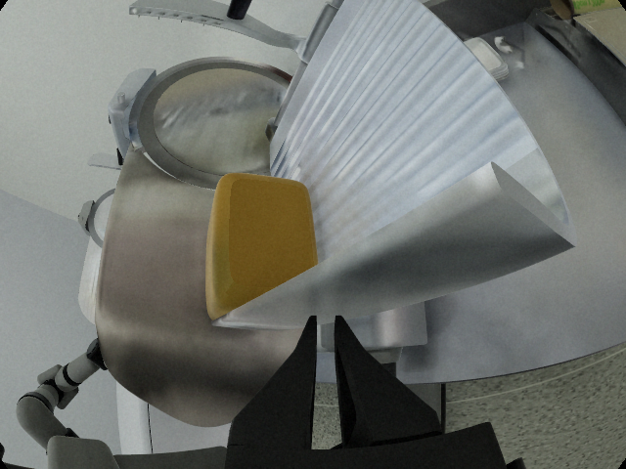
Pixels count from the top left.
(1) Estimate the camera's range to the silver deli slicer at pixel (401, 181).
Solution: Approximately 134 mm.
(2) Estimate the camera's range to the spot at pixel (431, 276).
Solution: Approximately 64 mm.
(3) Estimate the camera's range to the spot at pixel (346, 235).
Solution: Approximately 182 mm.
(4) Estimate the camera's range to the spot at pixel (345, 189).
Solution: Approximately 186 mm.
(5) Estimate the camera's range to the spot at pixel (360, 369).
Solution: Approximately 78 mm.
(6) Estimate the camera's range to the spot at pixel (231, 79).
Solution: Approximately 408 mm.
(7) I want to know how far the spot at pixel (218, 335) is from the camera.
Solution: I'd say 254 mm.
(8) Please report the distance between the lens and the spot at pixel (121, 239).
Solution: Maybe 248 mm.
